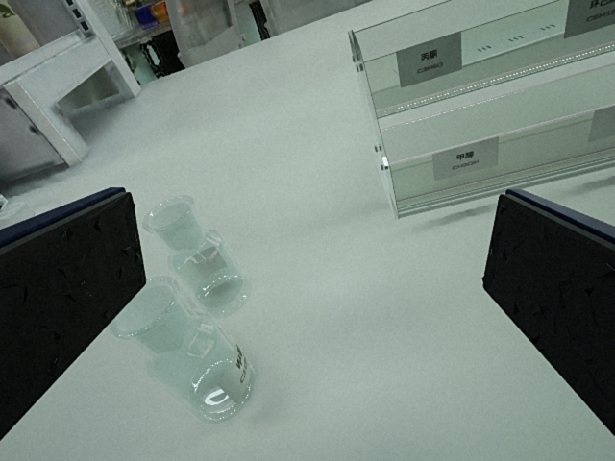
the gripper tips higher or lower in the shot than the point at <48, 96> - Lower
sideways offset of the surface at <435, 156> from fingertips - Right by 3 inches
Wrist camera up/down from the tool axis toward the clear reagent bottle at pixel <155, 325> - Down
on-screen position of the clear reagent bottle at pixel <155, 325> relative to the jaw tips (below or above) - Below
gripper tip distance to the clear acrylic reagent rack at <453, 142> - 11 inches
